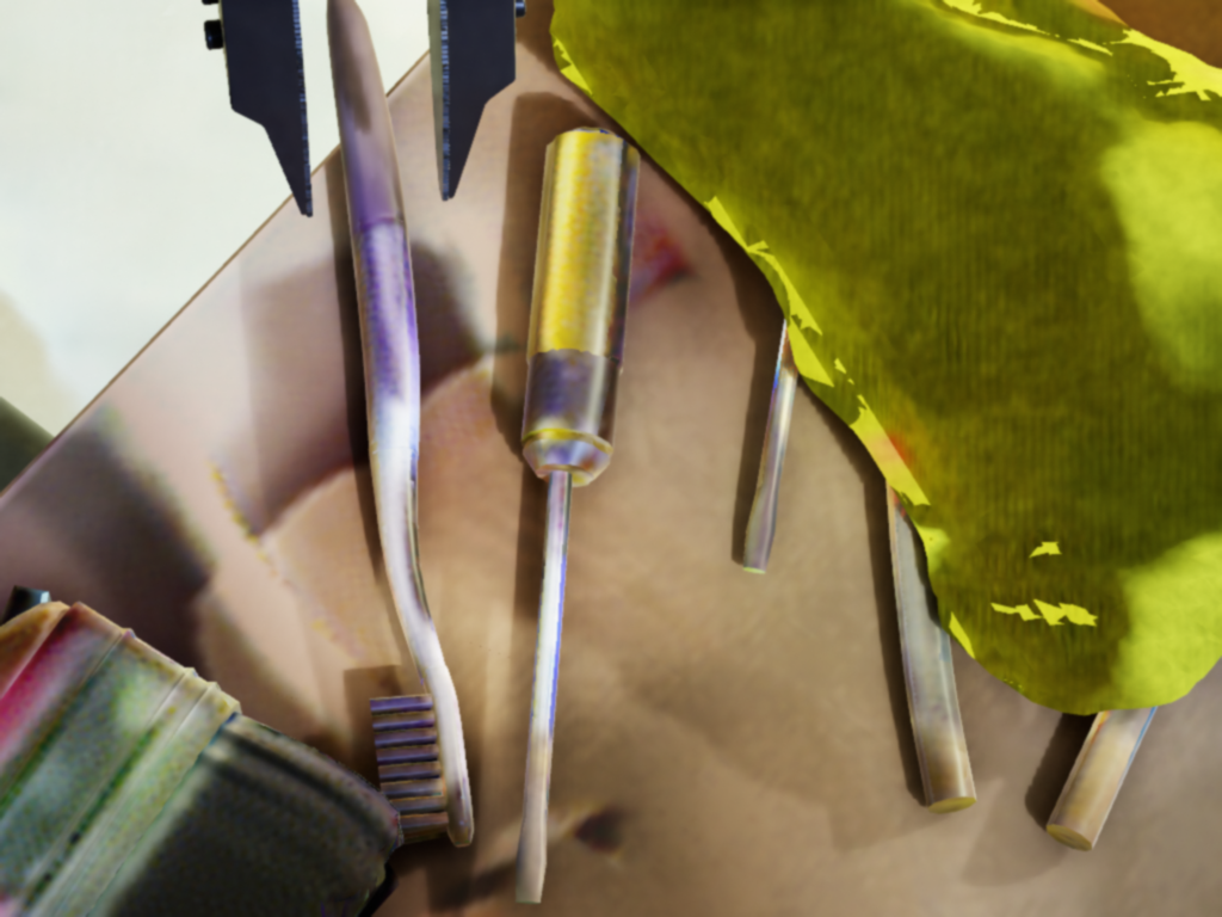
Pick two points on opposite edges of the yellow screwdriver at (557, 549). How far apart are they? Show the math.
Physical span ≈ 15.5 cm
Edges: (525, 902), (596, 127)
Apparent span = sqrt((596 - 525)^2 + (902 - 127)^2) = 778 px
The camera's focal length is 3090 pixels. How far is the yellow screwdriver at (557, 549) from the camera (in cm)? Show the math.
Distance = focal length * physical span / apparent span = 3090 * 15.5 / 778 = 61.6 cm
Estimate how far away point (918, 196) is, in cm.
58.7
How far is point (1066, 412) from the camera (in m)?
0.570
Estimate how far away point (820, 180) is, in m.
0.595
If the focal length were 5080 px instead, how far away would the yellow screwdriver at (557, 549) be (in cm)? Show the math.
Distance = focal length * physical span / apparent span = 5080 * 15.5 / 778 = 101.2 cm
